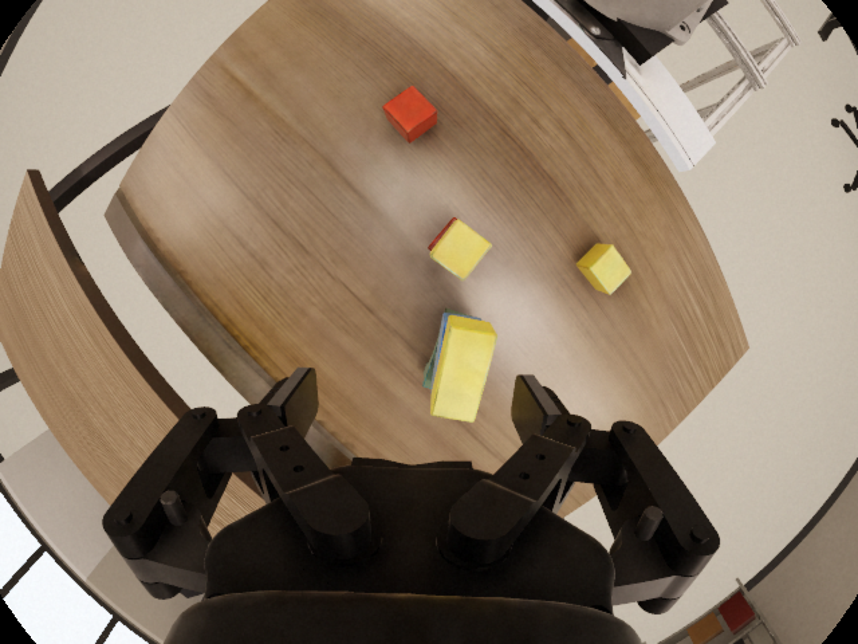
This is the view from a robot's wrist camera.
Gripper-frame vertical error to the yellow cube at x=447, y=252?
up: 5.2 centimeters
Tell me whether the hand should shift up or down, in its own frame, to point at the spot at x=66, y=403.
down
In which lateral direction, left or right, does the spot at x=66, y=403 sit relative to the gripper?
left
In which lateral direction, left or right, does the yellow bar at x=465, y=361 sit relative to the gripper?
right
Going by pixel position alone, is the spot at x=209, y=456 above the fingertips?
no
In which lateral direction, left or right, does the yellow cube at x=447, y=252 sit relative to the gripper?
right
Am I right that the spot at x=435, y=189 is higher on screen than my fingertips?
yes
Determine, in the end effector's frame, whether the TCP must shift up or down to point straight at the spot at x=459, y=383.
down
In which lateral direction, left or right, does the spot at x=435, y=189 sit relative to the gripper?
right
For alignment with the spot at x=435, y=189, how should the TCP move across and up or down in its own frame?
right: 1.3 centimeters; up: 9.9 centimeters
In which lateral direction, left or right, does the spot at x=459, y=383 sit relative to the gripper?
right
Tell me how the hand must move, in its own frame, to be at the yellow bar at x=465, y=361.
right: 2.9 centimeters; down: 1.0 centimeters; forward: 5.5 centimeters
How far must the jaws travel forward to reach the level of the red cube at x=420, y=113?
11.6 centimeters
